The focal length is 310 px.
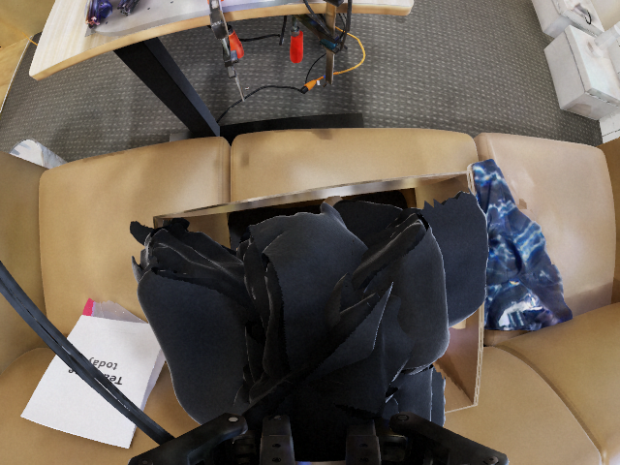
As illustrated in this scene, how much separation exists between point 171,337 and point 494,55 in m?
1.64

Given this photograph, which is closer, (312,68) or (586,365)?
(586,365)

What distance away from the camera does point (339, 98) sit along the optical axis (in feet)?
3.61

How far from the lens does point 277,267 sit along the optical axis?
168 mm

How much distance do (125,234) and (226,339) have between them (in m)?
0.51

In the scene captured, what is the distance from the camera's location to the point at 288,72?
3.635 feet

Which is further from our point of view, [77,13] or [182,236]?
[77,13]

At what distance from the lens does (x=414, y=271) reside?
19.5 cm

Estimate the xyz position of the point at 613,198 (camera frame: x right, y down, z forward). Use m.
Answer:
(1.014, -0.115, 0.667)

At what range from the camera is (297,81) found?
110.5 centimetres

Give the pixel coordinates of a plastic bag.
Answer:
(102, 309)

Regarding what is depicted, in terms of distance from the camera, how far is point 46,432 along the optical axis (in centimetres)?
30.8

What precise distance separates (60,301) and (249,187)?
0.58m

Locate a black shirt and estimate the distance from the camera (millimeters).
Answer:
(366,281), 195 millimeters

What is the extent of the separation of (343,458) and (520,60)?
1.75 m

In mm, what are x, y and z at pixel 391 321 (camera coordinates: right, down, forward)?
(50, 54, 178)

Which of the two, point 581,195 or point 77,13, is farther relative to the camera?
point 581,195

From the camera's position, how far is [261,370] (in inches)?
6.40

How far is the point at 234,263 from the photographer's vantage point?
0.25 metres

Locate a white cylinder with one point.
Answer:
[598, 43]
